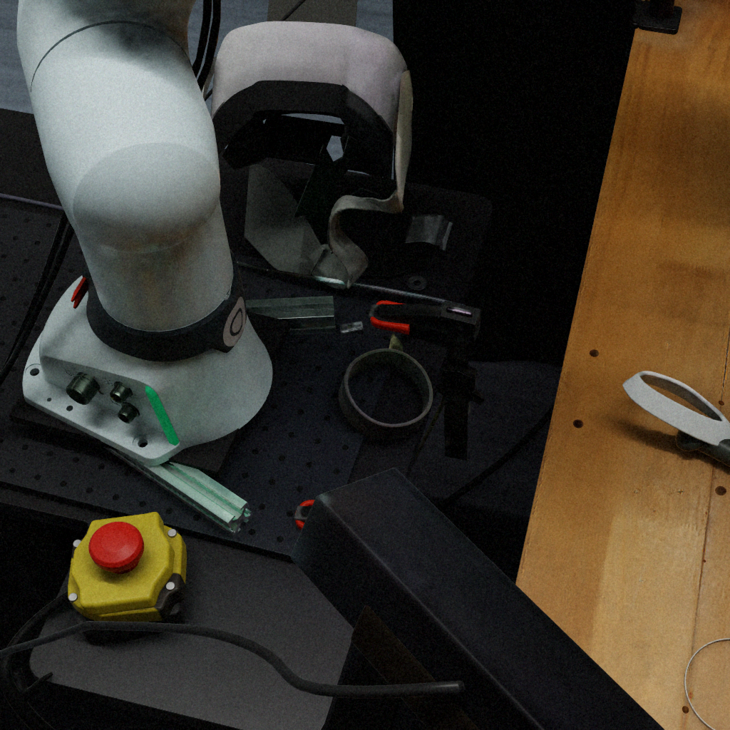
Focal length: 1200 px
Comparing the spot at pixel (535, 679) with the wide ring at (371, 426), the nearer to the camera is the spot at pixel (535, 679).
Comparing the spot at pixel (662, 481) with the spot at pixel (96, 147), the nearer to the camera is the spot at pixel (96, 147).
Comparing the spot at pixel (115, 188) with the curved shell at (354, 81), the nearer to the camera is the spot at pixel (115, 188).
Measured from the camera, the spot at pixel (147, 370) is 0.97 m away.
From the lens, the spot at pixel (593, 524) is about 1.00 m away.
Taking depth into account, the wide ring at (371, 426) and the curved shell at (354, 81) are 0.30 m apart.
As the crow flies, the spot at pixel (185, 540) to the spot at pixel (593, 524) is 0.35 m.
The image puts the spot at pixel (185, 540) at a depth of 1.03 m.
